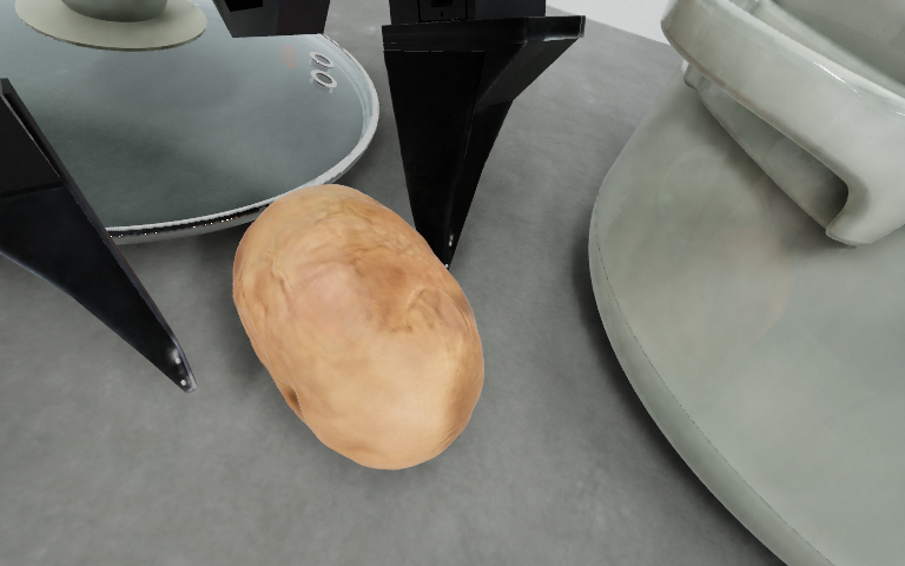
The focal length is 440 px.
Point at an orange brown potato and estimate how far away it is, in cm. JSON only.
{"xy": [358, 357], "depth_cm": 9.6}
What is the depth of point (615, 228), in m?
0.16
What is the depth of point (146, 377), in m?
0.13
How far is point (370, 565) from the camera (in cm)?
11.6
